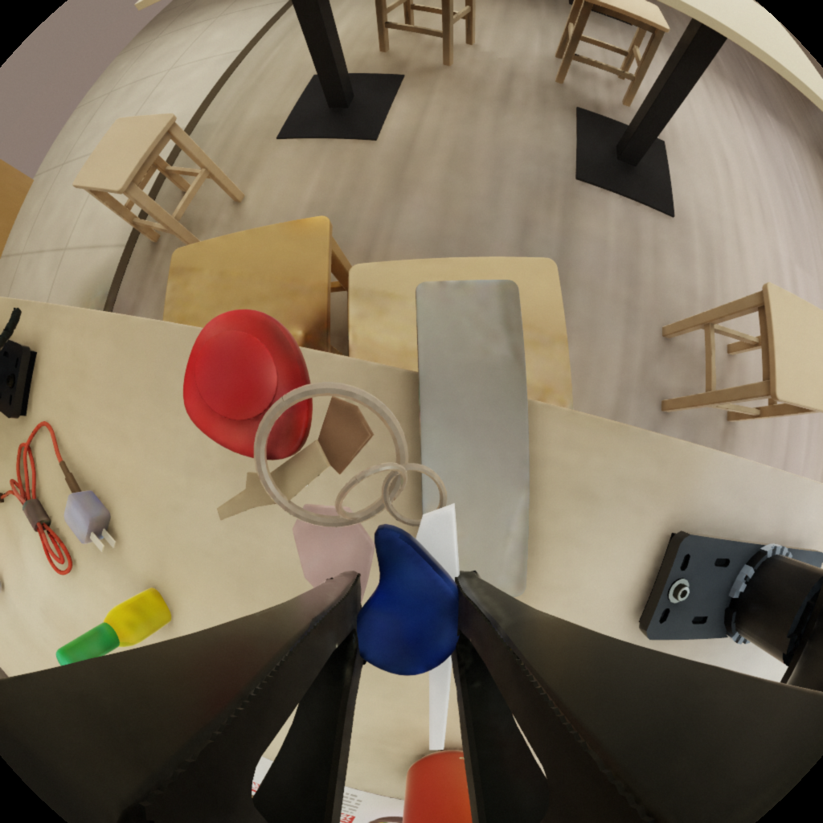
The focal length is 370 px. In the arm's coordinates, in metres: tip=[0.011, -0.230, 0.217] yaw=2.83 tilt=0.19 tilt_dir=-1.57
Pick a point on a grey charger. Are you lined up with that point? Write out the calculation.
Grey charger: pixel (80, 504)
Spot straight below the gripper: (422, 498)
Error right in the image ≈ -0.245 m
Error up in the image ≈ -0.020 m
Image right, in the arm's axes = (cos(yaw), sin(yaw)) = (cos(2.83), sin(2.83)) = (-0.952, 0.307)
Image up, in the arm's axes = (-sin(yaw), cos(yaw)) = (-0.307, -0.952)
Move = error right × image right + error up × image up = -0.245 × (-0.952, 0.307) + (-0.020) × (-0.307, -0.952) = (0.239, -0.056) m
Target = tip + move = (0.011, -0.230) + (0.239, -0.056) = (0.250, -0.286) m
Length of the move = √(0.239² + (-0.056)²) = 0.245 m
Lined up (within 0.02 m)? 0.245 ≥ 0.02, so no
